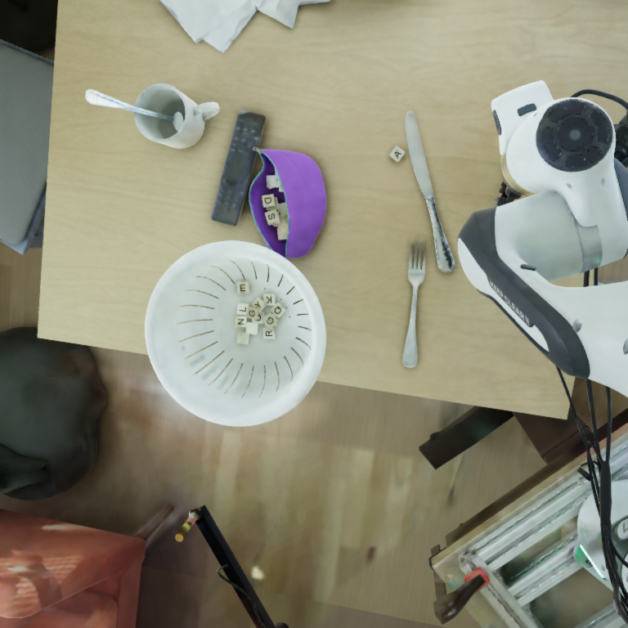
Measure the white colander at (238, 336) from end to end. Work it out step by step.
Real size ≈ 26.3 cm
Edge pixels: (169, 267), (301, 399)
Size in the image = √((301 − 169)² + (399 − 267)²) = 187 px
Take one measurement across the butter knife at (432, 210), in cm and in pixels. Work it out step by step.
Real size ≈ 25.5 cm
Edge pixels: (407, 112), (448, 272)
Size in the image = √((448 − 407)² + (272 − 112)²) = 165 px
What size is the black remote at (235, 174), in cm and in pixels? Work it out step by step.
Real size ≈ 17.8 cm
Edge pixels: (223, 223), (252, 112)
Size in the image = √((252 − 223)² + (223 − 112)²) = 115 px
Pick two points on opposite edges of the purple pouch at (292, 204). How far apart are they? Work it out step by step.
Real size ≈ 12.3 cm
Edge pixels: (248, 200), (326, 208)
Size in the image = √((326 − 248)² + (208 − 200)²) = 78 px
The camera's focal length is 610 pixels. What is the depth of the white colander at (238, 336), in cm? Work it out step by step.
Distance = focal length × real size / size in the image = 610 × 26.3 / 187 = 85.8 cm
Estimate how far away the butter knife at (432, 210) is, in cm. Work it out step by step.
Distance = focal length × real size / size in the image = 610 × 25.5 / 165 = 94.3 cm
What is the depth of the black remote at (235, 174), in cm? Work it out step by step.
Distance = focal length × real size / size in the image = 610 × 17.8 / 115 = 94.4 cm
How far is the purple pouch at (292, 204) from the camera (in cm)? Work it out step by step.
Distance = focal length × real size / size in the image = 610 × 12.3 / 78 = 96.2 cm
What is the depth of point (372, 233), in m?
0.970
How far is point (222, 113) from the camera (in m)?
0.980
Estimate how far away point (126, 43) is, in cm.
98.8
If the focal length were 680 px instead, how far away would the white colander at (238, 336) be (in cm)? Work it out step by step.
Distance = focal length × real size / size in the image = 680 × 26.3 / 187 = 95.6 cm
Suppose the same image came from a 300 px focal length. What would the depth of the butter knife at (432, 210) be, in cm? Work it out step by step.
Distance = focal length × real size / size in the image = 300 × 25.5 / 165 = 46.4 cm
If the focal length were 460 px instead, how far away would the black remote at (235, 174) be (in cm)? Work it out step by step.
Distance = focal length × real size / size in the image = 460 × 17.8 / 115 = 71.2 cm
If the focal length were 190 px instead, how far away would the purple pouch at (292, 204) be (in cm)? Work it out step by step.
Distance = focal length × real size / size in the image = 190 × 12.3 / 78 = 30.0 cm
